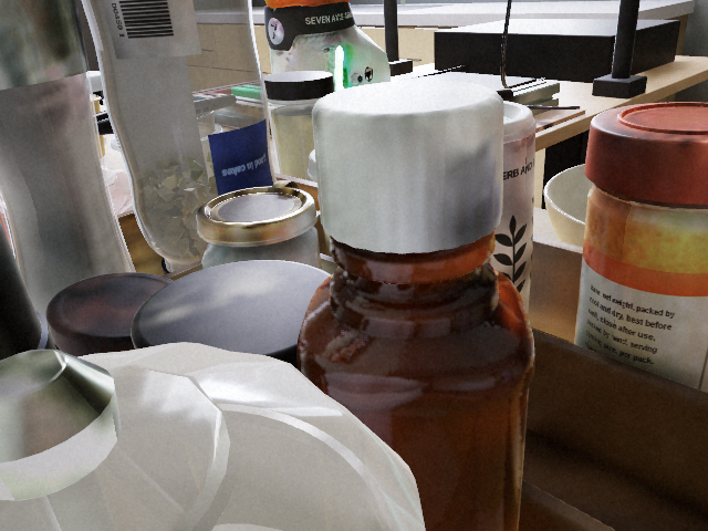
(1) The point at (406, 444) and the point at (668, 79): which one is nearer to the camera?
Solution: the point at (406, 444)
(2) Order the point at (654, 517) and the point at (285, 208) by distance to the camera: which is closest?
Solution: the point at (654, 517)
(3) Is the point at (319, 169) at a shallower depth than the point at (667, 168)?
Solution: yes
(4) In three-dimensional space, how far apart are the point at (285, 208) and the point at (668, 79)?
Solution: roughly 46.1 inches
(5) Depth reading at the point at (624, 464)?
Solution: roughly 7.8 inches
